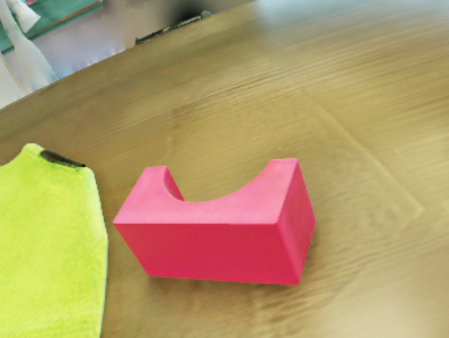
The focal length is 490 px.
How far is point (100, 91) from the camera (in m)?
0.323
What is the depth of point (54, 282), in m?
0.192
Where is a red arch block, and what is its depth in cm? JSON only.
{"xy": [272, 237], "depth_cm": 13.8}
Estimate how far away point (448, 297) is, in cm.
13.0
